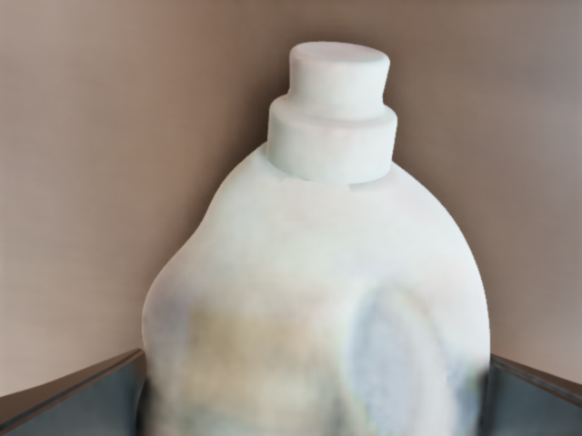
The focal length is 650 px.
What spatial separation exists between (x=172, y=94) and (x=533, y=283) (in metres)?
0.081

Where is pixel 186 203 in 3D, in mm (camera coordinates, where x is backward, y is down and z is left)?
(-124, -3, 20)

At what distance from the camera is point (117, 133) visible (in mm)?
116

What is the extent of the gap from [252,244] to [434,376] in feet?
0.127

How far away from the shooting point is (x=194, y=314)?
0.327 feet

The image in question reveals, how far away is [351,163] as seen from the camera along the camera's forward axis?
89mm

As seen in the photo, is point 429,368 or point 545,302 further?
point 545,302

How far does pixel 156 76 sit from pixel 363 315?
53 mm

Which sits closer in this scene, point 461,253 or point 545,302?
point 461,253

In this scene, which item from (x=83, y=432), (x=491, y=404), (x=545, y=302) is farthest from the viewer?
(x=545, y=302)

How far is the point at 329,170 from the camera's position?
0.291 ft

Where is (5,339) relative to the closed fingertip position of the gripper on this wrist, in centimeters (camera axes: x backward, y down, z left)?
(-1.1, -0.3, 6.4)

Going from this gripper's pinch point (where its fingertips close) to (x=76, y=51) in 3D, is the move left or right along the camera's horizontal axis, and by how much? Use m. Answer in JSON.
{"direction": "left", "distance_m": 0.038}

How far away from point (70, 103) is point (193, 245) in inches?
1.40

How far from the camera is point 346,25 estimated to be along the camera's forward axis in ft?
0.349

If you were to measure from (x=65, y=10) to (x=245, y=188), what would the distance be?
43mm

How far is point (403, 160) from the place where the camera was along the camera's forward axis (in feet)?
0.391

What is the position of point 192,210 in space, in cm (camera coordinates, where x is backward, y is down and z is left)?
(-12.4, -0.1, 1.9)

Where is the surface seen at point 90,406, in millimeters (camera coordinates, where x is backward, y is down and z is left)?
(-93, 27, 29)

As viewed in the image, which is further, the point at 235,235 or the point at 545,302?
the point at 545,302

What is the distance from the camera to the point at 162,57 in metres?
0.109

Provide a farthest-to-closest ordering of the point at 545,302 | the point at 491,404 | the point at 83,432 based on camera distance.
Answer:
the point at 545,302 → the point at 491,404 → the point at 83,432

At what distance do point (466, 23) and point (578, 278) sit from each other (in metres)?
0.060

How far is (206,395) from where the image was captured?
0.346 ft

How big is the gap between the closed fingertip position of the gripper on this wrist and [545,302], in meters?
0.053

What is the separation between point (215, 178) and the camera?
0.397 feet
